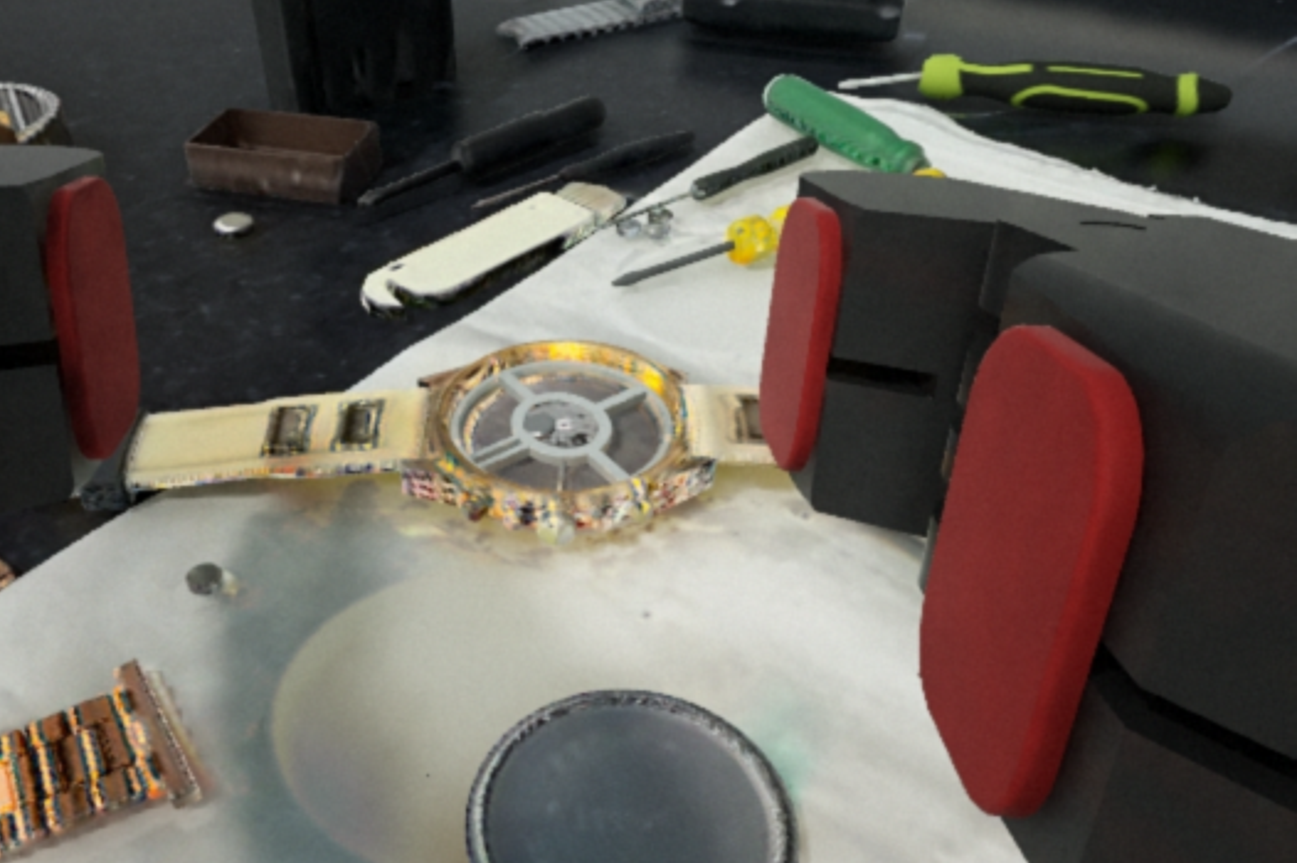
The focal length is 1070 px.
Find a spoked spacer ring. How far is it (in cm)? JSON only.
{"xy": [612, 472], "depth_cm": 20.1}
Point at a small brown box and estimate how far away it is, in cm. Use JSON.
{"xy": [215, 161], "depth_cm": 31.0}
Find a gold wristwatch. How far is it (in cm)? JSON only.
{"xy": [265, 437], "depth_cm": 21.1}
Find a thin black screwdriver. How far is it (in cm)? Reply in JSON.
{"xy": [659, 149], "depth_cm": 32.0}
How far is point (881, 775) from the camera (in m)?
0.165
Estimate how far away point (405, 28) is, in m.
0.345
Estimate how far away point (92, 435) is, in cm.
13.5
